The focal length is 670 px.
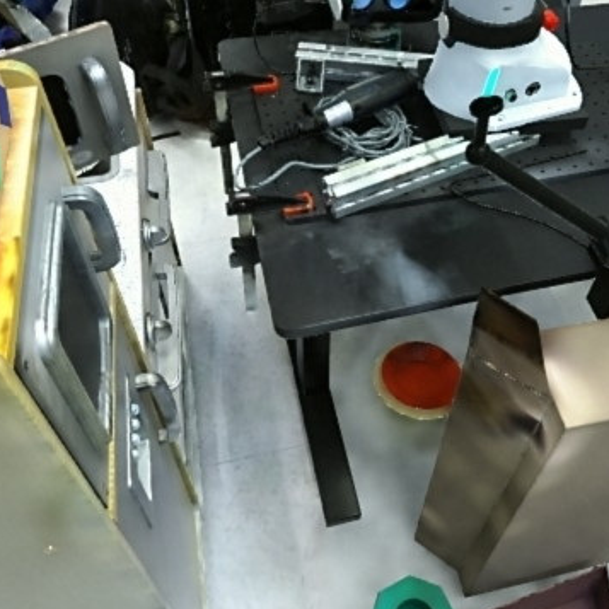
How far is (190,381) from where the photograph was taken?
1.513 meters

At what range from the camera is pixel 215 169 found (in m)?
1.947

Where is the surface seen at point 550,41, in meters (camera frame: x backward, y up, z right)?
(-0.842, 0.353, 0.330)

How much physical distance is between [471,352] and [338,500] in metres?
0.664

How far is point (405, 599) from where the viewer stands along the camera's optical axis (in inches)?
42.24

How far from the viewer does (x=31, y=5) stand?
2329 millimetres

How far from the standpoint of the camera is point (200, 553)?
1284 millimetres

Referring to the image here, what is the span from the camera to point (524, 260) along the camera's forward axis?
2.690ft

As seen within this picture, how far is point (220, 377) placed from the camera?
5.089ft

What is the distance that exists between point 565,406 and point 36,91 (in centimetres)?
60.0

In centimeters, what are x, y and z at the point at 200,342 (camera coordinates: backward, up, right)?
(-160.7, -7.9, -23.2)

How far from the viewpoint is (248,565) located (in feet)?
4.334

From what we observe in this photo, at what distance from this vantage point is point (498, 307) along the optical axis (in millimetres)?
696

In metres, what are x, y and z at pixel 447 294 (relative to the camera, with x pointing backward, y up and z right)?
(-0.793, 0.014, 0.173)
